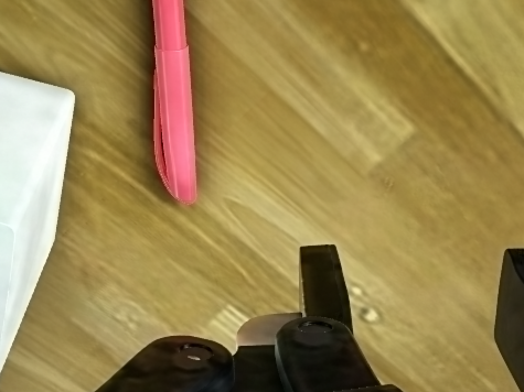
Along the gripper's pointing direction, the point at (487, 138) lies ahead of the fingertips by 14.9 cm.
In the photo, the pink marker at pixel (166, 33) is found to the left of the gripper.
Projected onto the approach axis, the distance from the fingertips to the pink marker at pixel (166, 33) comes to 12.9 cm.
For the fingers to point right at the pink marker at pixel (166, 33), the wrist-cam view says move up.
